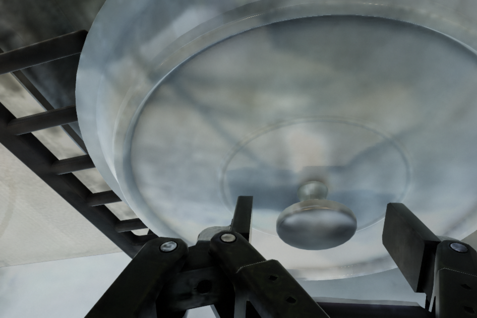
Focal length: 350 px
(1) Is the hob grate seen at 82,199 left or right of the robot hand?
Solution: left
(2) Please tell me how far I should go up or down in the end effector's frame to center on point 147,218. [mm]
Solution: 16 mm down
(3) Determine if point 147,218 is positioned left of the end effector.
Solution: yes
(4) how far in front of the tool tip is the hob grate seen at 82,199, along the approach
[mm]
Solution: 68 mm
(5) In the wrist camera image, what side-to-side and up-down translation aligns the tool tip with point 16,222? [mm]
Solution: 272 mm left; 90 mm down
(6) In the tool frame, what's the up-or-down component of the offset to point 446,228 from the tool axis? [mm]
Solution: 24 mm down
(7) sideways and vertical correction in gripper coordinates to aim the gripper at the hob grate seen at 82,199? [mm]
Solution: 149 mm left; 23 mm down
